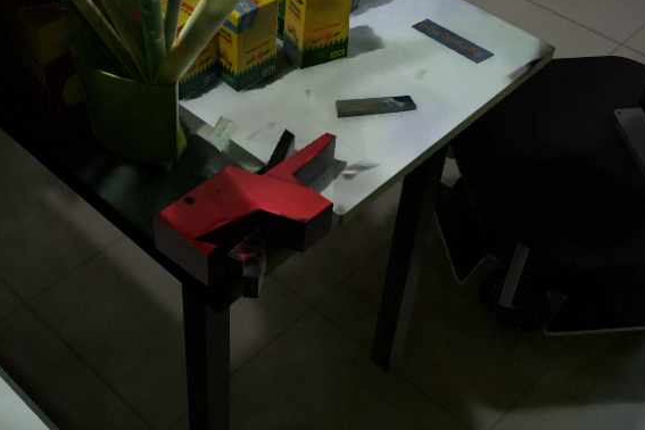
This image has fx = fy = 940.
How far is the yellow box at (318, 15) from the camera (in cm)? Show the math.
Actual size ≈ 8.0 cm
Opposite edges: (285, 13), (349, 18)
Size in pixels = √((349 − 285)² + (18 − 13)²) = 64 px
Distance = focal length × actual size / size in pixels = 940 × 8.0 / 64 = 117.5 cm
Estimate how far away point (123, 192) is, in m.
1.062
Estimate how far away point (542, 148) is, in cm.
171.5
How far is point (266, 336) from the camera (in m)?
1.809
